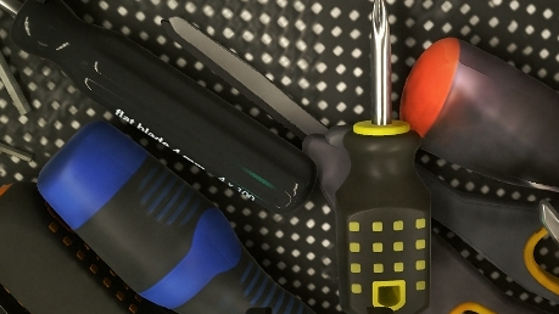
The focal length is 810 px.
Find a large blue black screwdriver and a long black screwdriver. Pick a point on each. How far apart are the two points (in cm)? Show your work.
Large blue black screwdriver: pixel (108, 188), depth ~ 24.0 cm
Long black screwdriver: pixel (94, 46), depth ~ 24.0 cm
Difference across the image ~ 4.2 cm
Depth difference = 24.0 - 24.0 = 0.0 cm
Total distance = sqrt(difference across the image**2 + depth difference**2) = sqrt(4.2**2 + 0.0**2) = 4.2 cm
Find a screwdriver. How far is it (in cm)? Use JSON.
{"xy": [531, 145], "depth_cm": 24.0}
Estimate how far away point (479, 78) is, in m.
0.233
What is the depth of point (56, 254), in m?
0.256
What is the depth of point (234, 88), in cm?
26.3
